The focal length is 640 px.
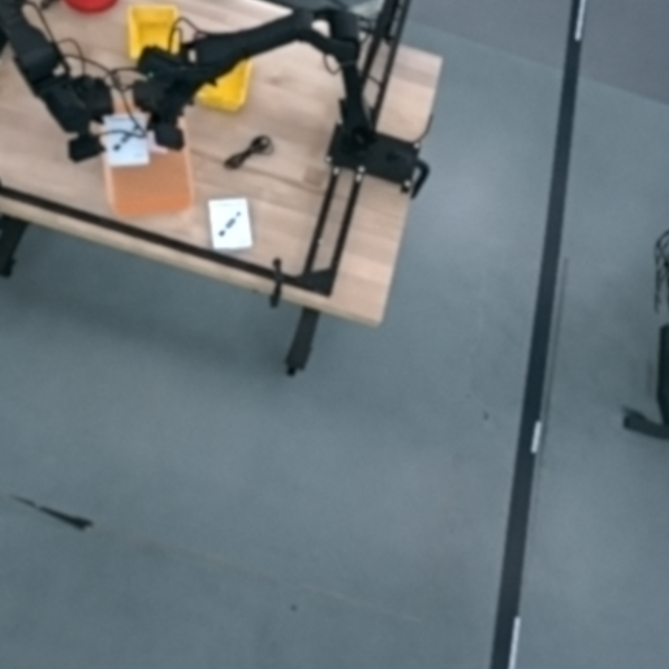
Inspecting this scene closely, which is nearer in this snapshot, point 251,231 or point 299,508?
point 251,231

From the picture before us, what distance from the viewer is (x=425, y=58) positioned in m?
1.638

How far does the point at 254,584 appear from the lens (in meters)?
1.948

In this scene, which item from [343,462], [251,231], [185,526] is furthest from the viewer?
[343,462]

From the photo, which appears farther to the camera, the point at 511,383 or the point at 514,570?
the point at 511,383

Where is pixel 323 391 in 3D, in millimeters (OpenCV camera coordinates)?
(-41, 186, 2158)

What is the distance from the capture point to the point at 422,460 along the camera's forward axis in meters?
2.158

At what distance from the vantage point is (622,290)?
2.498 meters

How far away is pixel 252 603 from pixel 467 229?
4.892 ft

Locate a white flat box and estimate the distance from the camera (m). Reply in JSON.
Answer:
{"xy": [229, 233], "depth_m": 1.373}

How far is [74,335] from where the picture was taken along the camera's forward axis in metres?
2.044

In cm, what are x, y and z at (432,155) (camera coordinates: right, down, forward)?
(38.3, -70.8, 251.8)

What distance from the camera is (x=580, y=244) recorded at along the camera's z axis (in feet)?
8.284

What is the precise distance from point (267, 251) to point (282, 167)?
219mm

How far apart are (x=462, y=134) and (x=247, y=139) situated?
4.475 ft

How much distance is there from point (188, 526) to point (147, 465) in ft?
0.731

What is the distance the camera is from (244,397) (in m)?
2.099

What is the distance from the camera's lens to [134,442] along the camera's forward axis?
78.33 inches
